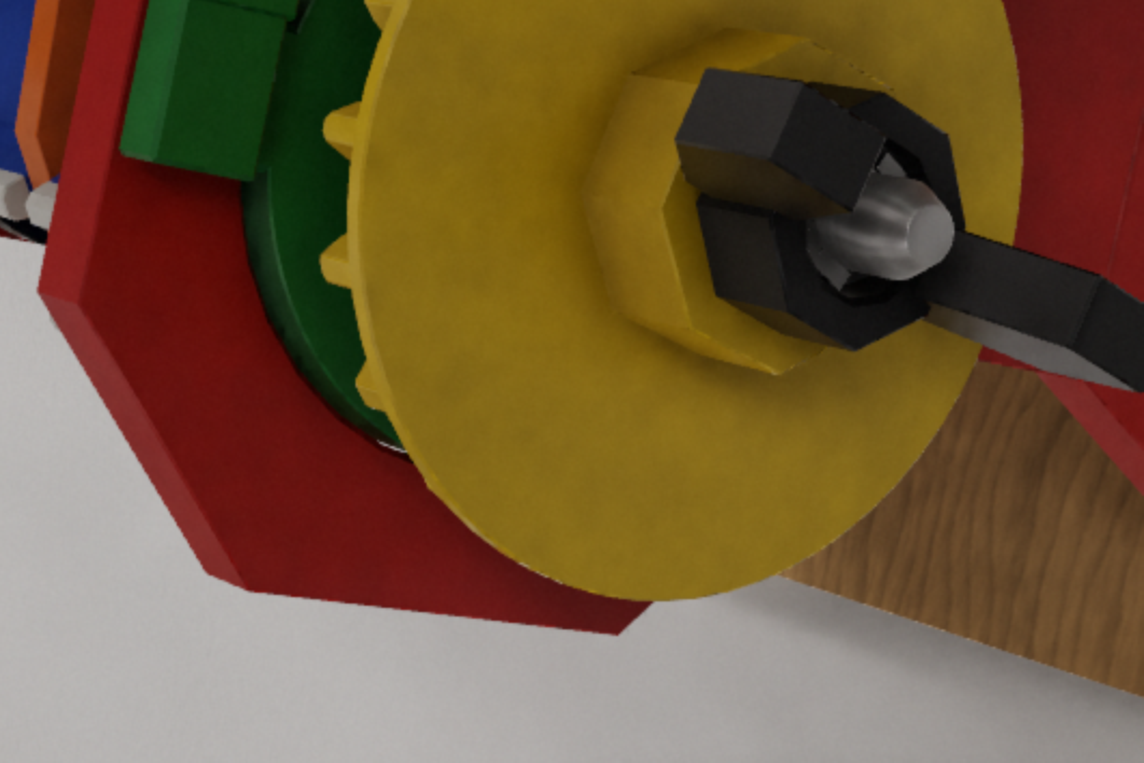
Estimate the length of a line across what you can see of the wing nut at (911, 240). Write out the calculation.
True size ≈ 2.1 cm
Opposite edges: (899, 329), (929, 123)
Size in the image = sqrt((929 - 899)^2 + (329 - 123)^2) = 208 px
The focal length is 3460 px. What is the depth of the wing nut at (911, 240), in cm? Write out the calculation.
Depth = focal length * true size / size in the image = 3460 * 2.1 / 208 = 34.9 cm
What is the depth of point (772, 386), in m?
0.37
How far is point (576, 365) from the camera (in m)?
0.36
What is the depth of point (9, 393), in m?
0.82
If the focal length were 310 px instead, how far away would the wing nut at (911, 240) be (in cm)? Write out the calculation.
Depth = focal length * true size / size in the image = 310 * 2.1 / 208 = 3.1 cm
